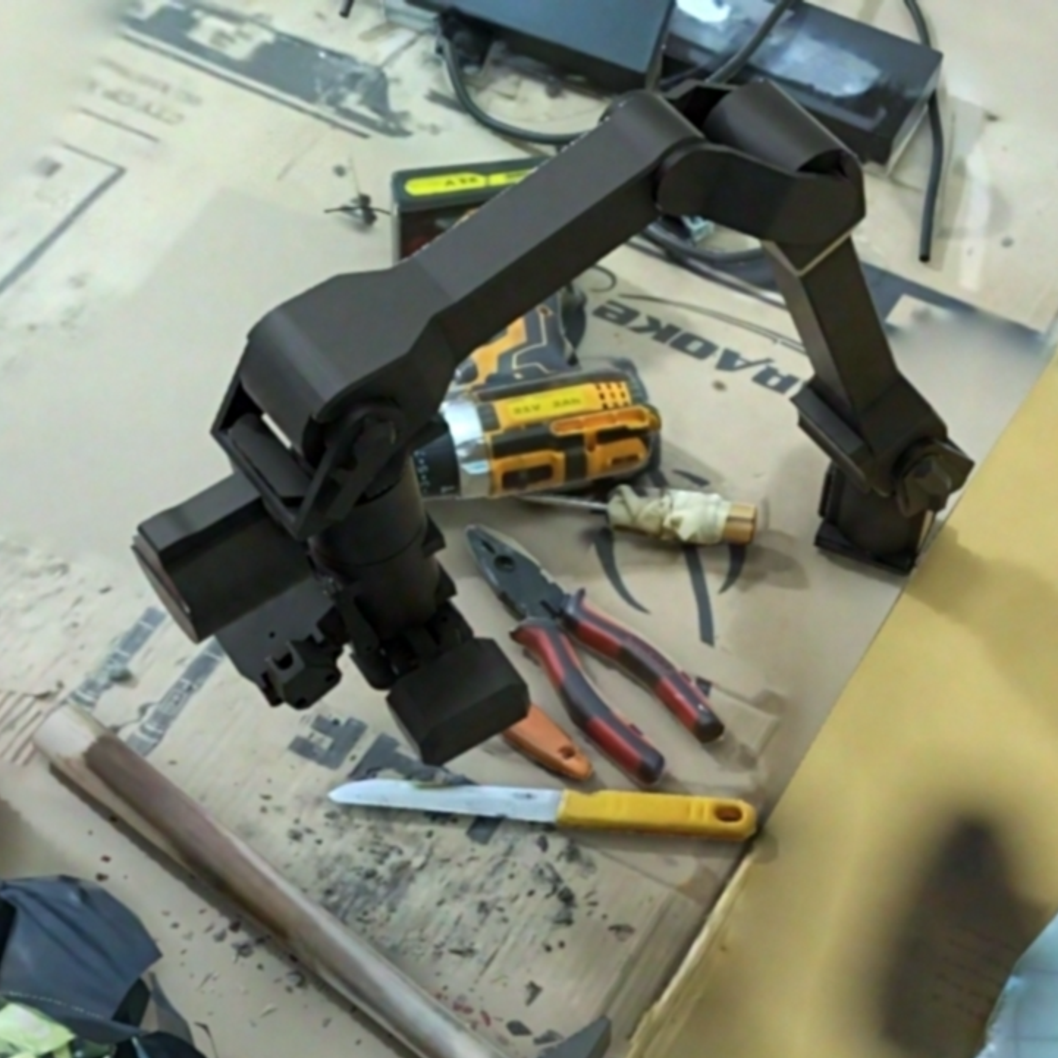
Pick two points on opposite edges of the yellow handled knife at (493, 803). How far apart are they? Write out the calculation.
Actual size: about 23.9 cm
Edge pixels: (330, 792), (755, 821)
Size in pixels = sqrt((755 - 330)^2 + (821 - 792)^2) = 426 px
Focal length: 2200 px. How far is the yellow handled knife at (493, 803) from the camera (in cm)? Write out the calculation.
Depth = focal length * actual size / size in pixels = 2200 * 23.9 / 426 = 123.4 cm
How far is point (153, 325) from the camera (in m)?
1.440
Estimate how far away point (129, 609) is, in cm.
129.7
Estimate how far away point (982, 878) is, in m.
1.255
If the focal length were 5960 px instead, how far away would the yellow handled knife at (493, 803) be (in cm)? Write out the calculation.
Depth = focal length * actual size / size in pixels = 5960 * 23.9 / 426 = 334.4 cm
